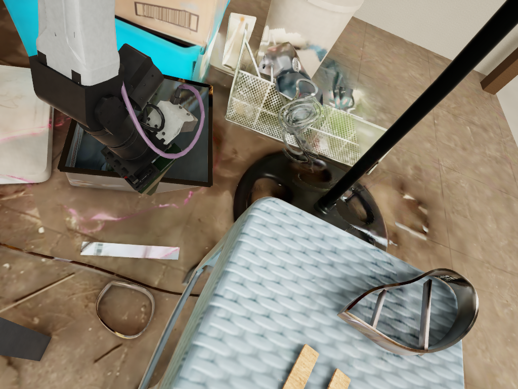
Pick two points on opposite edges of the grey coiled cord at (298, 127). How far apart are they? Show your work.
Physical span ≈ 23.2 cm
Endpoints: (294, 162), (306, 79)
Apparent span = √((306 - 294)² + (162 - 79)²) = 84 px
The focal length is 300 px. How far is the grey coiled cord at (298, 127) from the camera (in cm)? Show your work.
Distance = focal length × physical span / apparent span = 300 × 23.2 / 84 = 82.9 cm
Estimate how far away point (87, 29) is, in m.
0.275
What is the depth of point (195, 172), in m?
0.727
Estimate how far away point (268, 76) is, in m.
1.220
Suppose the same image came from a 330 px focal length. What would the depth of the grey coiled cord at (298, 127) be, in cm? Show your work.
Distance = focal length × physical span / apparent span = 330 × 23.2 / 84 = 91.1 cm
